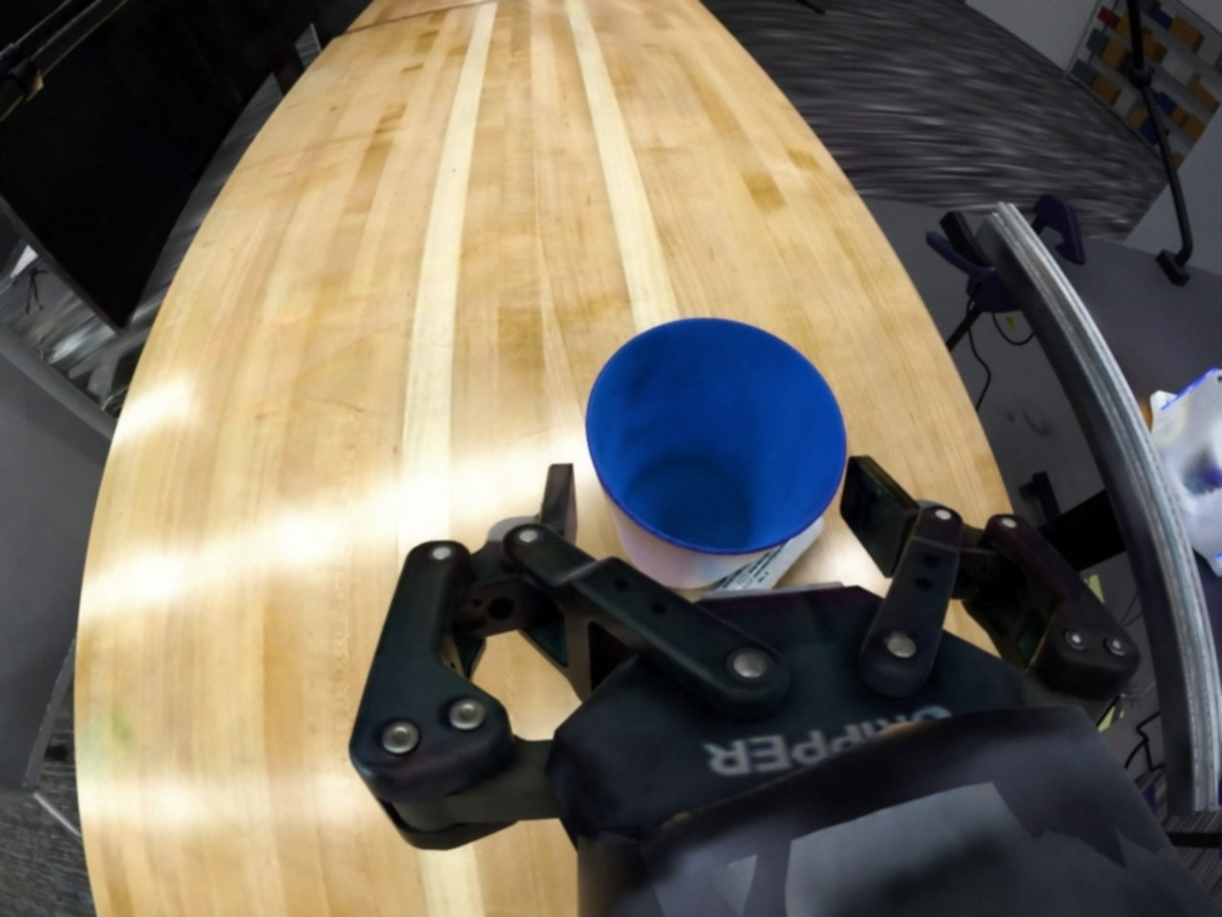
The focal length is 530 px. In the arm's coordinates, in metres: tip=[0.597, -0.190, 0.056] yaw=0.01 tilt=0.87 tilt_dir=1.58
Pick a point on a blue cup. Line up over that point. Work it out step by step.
Blue cup: at (682, 421)
Where the gripper would land: (680, 537)
Error right in the picture ~ 0.000 m
Error up in the picture ~ 0.041 m
Picture right, in the arm's axes = (cos(yaw), sin(yaw)) = (cos(0.01), sin(0.01)) = (1.000, 0.010)
Picture up, in the arm's axes = (-sin(yaw), cos(yaw)) = (-0.010, 1.000)
Move = error right * picture right + error up * picture up = 0.000 * (1.000, 0.010) + 0.041 * (-0.010, 1.000) = (0.000, 0.041) m
Goal = tip + move = (0.597, -0.190) + (0.000, 0.041) = (0.597, -0.149) m
Length of the move = sqrt(0.000**2 + 0.041**2) = 0.041 m
Lined up before moving (within 0.02 m)? 0.041 >= 0.02, so no
